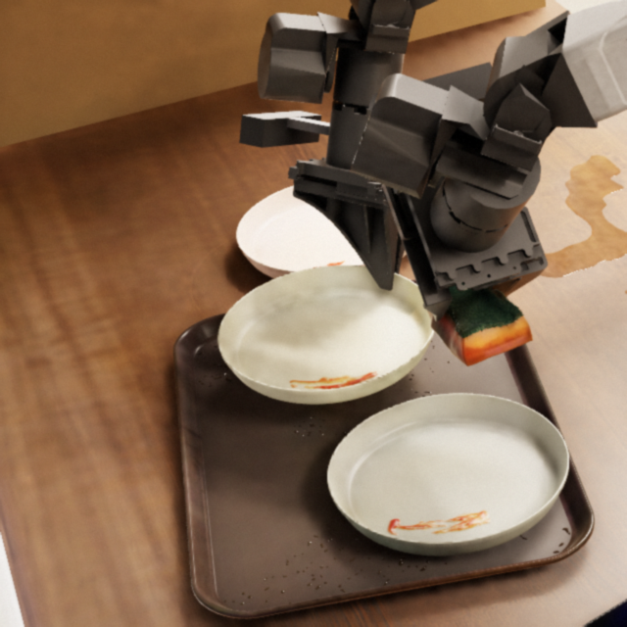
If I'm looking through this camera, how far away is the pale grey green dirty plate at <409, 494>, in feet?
The camera is 4.3 feet from the pale grey green dirty plate at <409, 494>.
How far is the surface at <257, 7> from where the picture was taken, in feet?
Roughly 6.4 feet from the viewpoint.
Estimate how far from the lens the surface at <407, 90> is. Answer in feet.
About 3.7 feet.
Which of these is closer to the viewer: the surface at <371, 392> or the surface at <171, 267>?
Going with the surface at <371, 392>.
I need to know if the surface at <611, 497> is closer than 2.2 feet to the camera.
No
